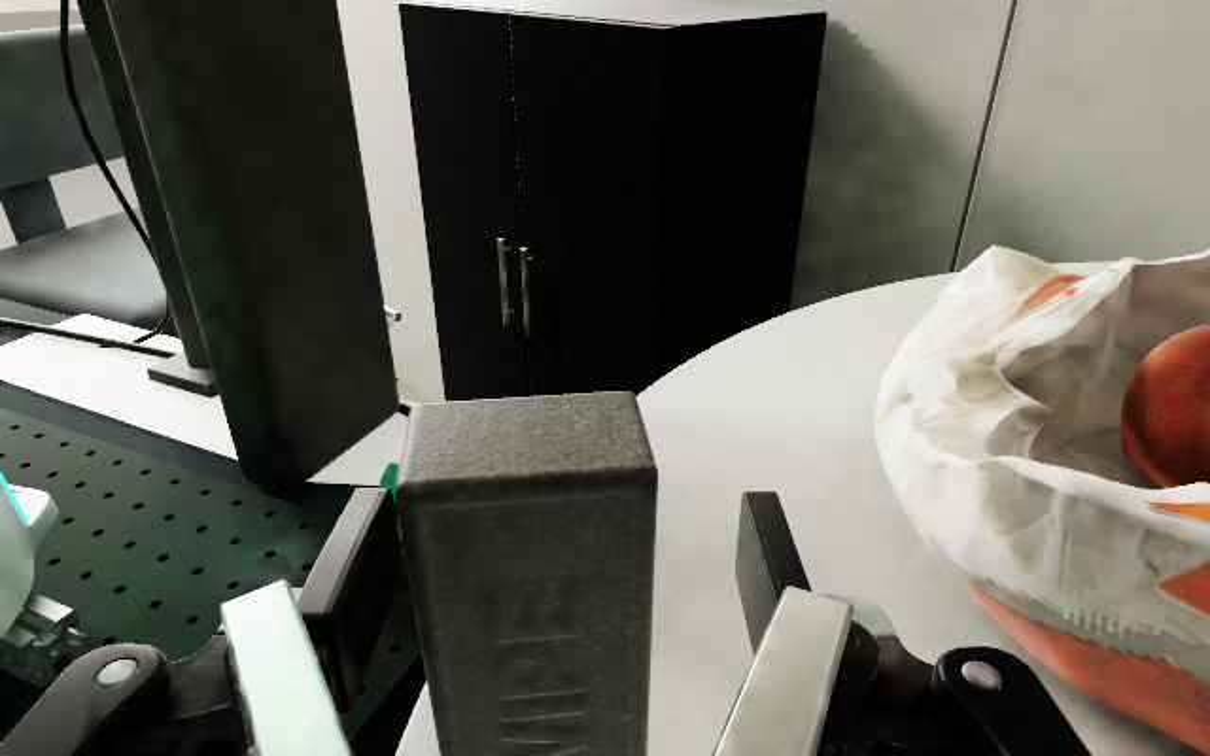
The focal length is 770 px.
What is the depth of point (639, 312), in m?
1.069
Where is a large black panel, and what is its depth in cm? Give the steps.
Pixel: (309, 348)
Opposite edges: (177, 251), (367, 196)
Size in pixels = √((367 − 177)² + (251 − 196)²) = 198 px
True size ≈ 11.4 cm
Distance from the camera = focal length × true size / size in pixels = 770 × 11.4 / 198 = 44.3 cm
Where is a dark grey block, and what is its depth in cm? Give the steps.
Pixel: (481, 499)
Opposite edges: (408, 573), (653, 573)
Size in pixels = 653 − 408 = 245 px
True size ≈ 4.9 cm
Distance from the camera = focal length × true size / size in pixels = 770 × 4.9 / 245 = 15.4 cm
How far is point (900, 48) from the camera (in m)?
1.011
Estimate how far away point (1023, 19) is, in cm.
89.8
